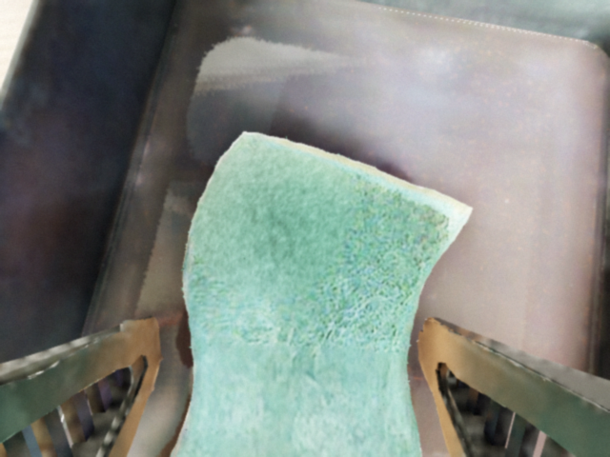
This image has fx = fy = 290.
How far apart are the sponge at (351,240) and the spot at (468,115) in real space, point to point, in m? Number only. 0.075
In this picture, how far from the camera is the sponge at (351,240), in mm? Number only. 73
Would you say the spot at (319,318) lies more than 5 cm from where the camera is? yes
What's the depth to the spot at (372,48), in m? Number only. 0.110
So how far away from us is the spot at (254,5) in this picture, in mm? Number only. 112
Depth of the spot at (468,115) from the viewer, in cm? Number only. 10.6
